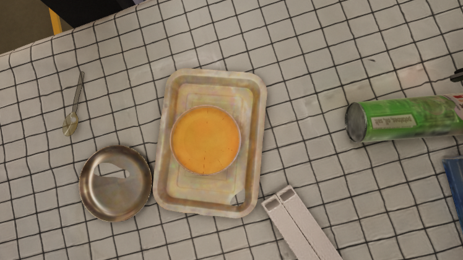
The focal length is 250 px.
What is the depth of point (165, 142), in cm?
45.0
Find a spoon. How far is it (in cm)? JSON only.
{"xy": [67, 123], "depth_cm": 48.3}
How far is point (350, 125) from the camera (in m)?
0.419
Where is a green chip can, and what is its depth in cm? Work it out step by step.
Location: (394, 121)
Edges: (426, 96), (429, 137)
Apparent span = sqrt((429 - 426)^2 + (137 - 96)^2) = 41 px
True span: about 6.4 cm
Depth = focal length * true span / apparent span = 250 * 6.4 / 41 = 39.0 cm
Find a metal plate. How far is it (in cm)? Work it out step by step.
Location: (116, 192)
Edges: (88, 211), (142, 156)
Apparent span = sqrt((142 - 88)^2 + (211 - 156)^2) = 77 px
True span: about 14.0 cm
Depth = focal length * true span / apparent span = 250 * 14.0 / 77 = 45.5 cm
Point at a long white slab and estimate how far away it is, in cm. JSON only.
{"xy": [304, 236], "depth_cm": 40.7}
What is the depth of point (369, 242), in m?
0.409
